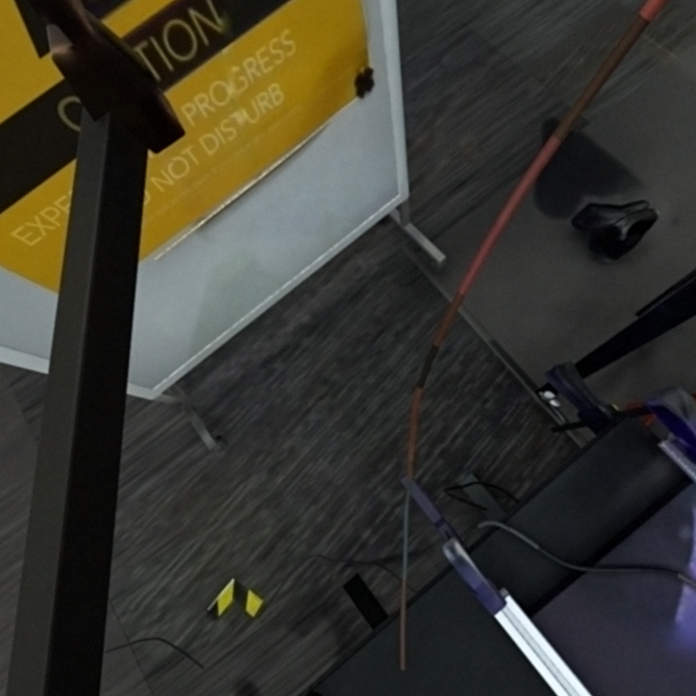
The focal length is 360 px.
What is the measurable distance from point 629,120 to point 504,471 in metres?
1.707

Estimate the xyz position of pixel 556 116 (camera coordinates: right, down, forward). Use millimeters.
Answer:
(1014, -1059, 1714)

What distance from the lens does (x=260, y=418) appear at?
155.6 cm

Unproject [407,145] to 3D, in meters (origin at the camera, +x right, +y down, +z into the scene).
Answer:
(0.322, -0.948, 1.847)

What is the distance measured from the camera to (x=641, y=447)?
1.259ft

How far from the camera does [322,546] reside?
1.324 meters

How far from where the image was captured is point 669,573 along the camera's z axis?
31.5 centimetres

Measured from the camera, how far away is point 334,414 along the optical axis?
1486 mm

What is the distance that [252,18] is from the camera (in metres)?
0.774

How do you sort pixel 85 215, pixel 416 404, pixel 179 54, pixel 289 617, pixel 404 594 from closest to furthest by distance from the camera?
pixel 85 215
pixel 416 404
pixel 404 594
pixel 179 54
pixel 289 617

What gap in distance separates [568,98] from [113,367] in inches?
89.81

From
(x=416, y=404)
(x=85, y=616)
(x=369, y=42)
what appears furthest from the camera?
(x=369, y=42)

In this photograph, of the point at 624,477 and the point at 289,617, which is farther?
the point at 289,617

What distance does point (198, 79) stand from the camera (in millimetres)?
793

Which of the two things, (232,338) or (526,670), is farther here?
(232,338)

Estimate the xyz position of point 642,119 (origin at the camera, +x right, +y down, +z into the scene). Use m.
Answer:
(1.375, -1.020, 1.612)

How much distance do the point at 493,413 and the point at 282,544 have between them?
974 mm

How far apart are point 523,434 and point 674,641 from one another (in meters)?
1.051

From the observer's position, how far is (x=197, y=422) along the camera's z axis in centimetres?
148.9

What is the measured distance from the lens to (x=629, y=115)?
163.5 cm

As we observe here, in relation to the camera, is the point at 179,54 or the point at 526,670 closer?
the point at 526,670

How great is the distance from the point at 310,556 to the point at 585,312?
1.465m

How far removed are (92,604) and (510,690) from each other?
0.431 m
